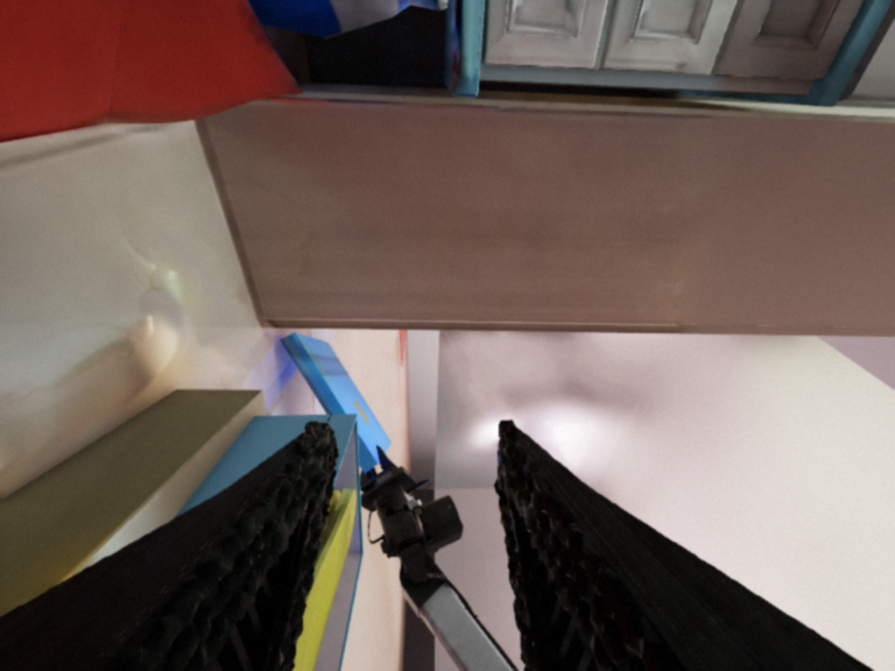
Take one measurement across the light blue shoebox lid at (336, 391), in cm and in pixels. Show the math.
Physical span ≈ 29.4 cm
Opposite edges: (299, 333), (379, 460)
Apparent span = √((379 - 299)² + (460 - 333)²) = 150 px
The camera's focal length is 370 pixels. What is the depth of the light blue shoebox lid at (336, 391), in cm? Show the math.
Depth = focal length × physical span / apparent span = 370 × 29.4 / 150 = 72.5 cm
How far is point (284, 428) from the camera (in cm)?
38.3
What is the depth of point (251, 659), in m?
0.066
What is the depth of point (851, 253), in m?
0.580
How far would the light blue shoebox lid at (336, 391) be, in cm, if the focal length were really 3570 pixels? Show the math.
Depth = focal length × physical span / apparent span = 3570 × 29.4 / 150 = 699.7 cm
